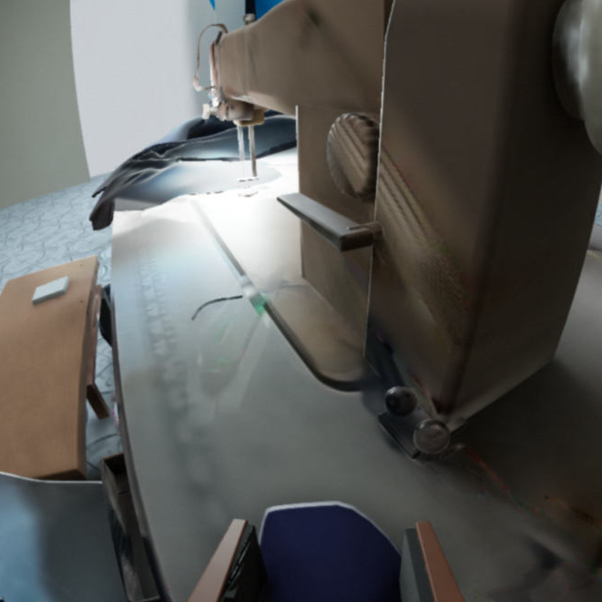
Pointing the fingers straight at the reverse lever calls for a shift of 0.2 centimeters to the right and 9.6 centimeters up.
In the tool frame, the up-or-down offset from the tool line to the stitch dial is 14.7 centimeters up.
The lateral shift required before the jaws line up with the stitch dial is 0.5 centimeters to the right.
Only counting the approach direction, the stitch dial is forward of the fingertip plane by 9.5 centimeters.
